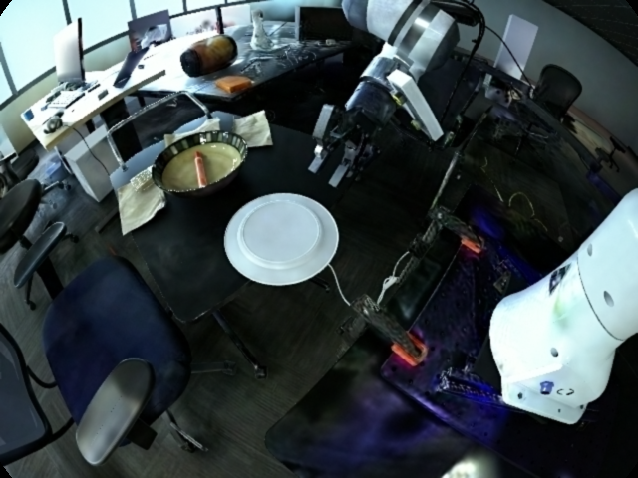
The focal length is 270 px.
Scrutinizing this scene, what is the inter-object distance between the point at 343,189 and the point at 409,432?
0.426 meters

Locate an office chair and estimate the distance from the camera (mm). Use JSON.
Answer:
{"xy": [115, 339], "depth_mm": 518}

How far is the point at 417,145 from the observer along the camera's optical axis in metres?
1.942

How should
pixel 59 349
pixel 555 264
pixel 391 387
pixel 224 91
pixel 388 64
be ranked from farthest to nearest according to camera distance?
1. pixel 224 91
2. pixel 59 349
3. pixel 555 264
4. pixel 388 64
5. pixel 391 387

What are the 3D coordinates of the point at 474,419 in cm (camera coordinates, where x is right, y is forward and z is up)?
(18.2, 22.8, -21.3)

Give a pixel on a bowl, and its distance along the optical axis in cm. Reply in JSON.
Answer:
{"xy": [215, 154], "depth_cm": 54.3}

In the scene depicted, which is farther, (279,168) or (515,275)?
(279,168)

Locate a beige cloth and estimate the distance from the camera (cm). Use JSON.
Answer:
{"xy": [129, 204], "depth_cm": 46.5}

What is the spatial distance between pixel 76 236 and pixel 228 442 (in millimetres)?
1488

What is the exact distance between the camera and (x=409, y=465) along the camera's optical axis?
21.0 cm

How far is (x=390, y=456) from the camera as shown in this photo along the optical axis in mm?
219

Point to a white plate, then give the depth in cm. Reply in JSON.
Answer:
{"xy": [299, 244], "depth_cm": 41.6}

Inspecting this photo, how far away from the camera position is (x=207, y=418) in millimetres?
798

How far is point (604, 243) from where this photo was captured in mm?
131

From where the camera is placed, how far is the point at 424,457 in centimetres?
21.5

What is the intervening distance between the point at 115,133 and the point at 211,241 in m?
1.368

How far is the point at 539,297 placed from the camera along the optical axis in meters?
0.209

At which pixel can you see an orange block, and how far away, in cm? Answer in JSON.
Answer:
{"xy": [222, 83], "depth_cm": 113.7}

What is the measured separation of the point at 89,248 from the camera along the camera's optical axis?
3.952 ft

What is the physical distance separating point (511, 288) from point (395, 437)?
251 mm

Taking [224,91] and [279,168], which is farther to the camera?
[224,91]

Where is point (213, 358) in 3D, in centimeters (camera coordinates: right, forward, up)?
(-42.3, 95.1, -47.9)
